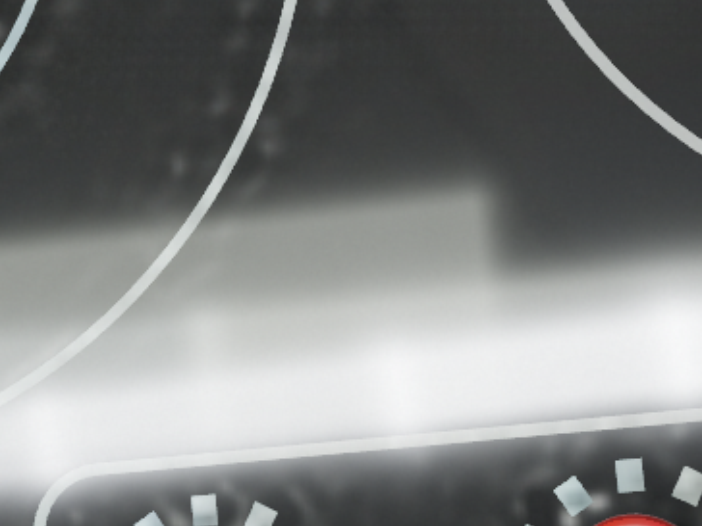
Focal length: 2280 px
Question: Based on this photo, what's the distance between the point at <240, 8> and the point at <382, 272>? I need it in mm.
Answer: Around 27 millimetres.

Question: Looking at this photo, what's the depth of the point at <76, 394>? I need it in mm.
Answer: Around 200 millimetres.

Question: Measure the point at <47, 29> to the point at <413, 428>, straight line. I need it in mm.
Answer: Around 49 millimetres.

Question: What's the depth to the point at <201, 257>? I need it in mm.
Answer: Around 199 millimetres.

Question: What is the distance between the point at <76, 394> and the point at <201, 257>, measured point to point? I need it in mm.
Answer: Around 16 millimetres.

Question: Need depth of the point at <616, 45> from the camera. I need it in mm.
Answer: Around 194 millimetres.

